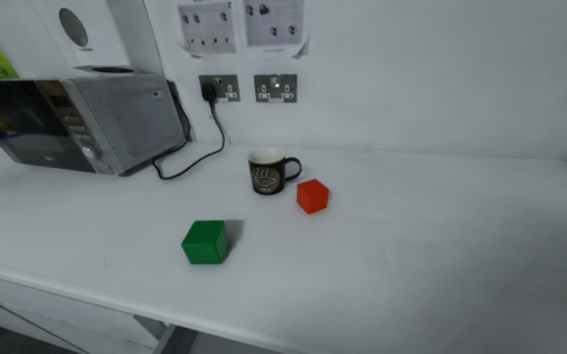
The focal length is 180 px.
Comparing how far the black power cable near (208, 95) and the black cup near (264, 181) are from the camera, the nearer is the black cup.
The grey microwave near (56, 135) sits 46.7 cm from the camera.
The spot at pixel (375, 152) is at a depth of 63.2 cm.
